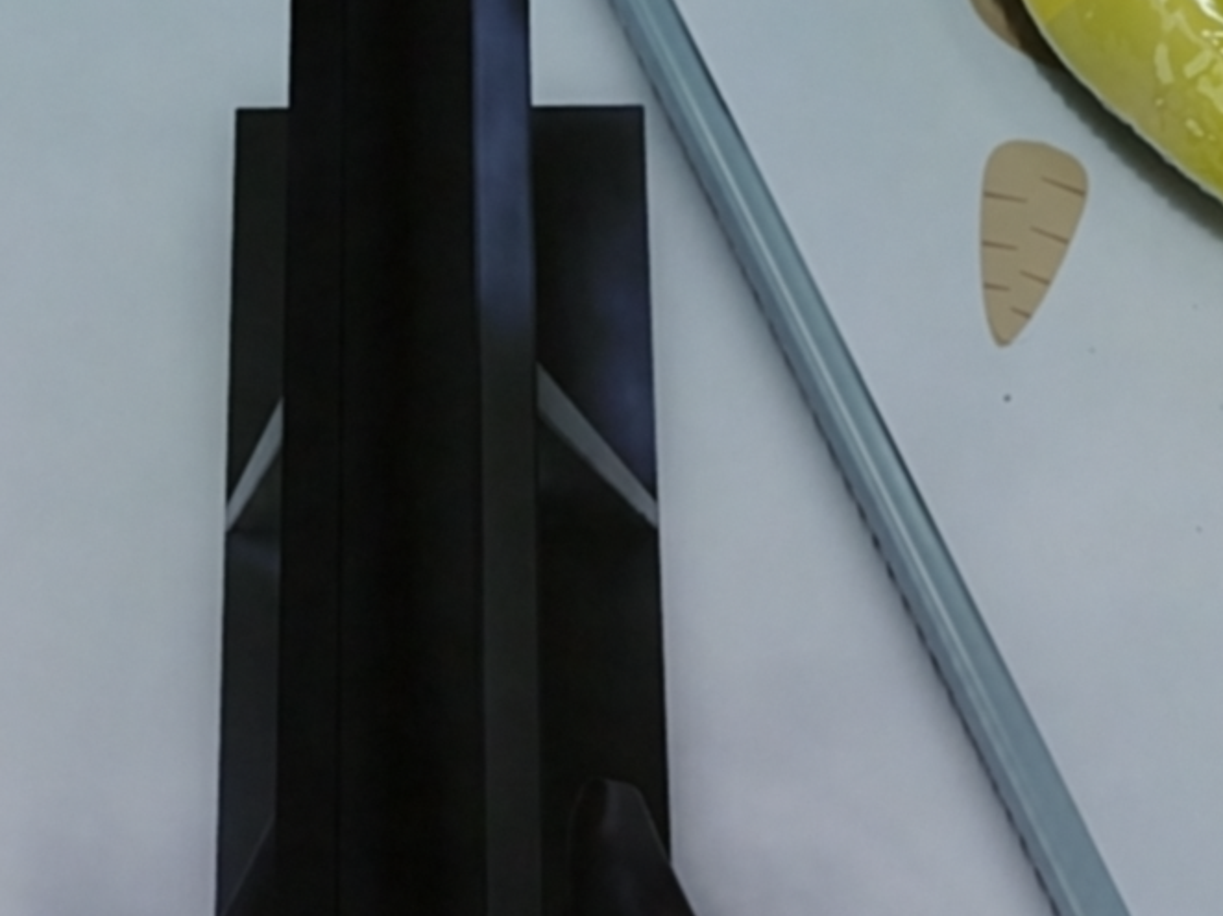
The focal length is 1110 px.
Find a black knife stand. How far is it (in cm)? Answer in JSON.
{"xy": [368, 566], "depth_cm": 10.4}
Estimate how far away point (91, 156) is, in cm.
25.2
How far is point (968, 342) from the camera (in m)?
0.24
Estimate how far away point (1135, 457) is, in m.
0.23
